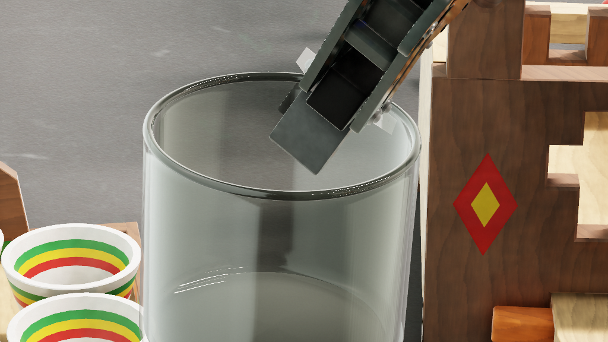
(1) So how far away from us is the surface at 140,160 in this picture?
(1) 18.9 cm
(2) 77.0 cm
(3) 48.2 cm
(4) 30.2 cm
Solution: (2)
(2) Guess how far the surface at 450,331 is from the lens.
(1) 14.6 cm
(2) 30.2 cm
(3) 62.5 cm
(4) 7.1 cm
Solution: (3)
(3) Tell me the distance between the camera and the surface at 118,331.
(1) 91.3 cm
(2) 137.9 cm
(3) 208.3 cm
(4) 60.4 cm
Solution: (4)
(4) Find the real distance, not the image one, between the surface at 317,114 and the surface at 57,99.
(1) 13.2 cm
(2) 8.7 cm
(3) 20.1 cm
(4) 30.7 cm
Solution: (4)
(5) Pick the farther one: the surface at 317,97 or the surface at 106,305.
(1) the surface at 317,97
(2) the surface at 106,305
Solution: (2)
